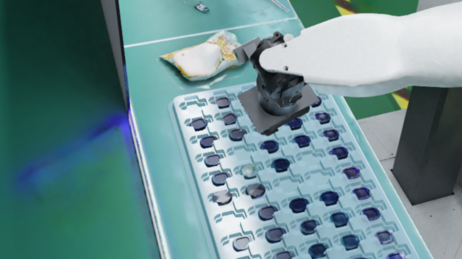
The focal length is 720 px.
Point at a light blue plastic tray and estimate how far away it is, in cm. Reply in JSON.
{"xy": [303, 172], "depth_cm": 114.3}
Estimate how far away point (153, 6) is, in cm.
149.3
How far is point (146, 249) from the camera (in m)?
1.026
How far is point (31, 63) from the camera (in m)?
1.320
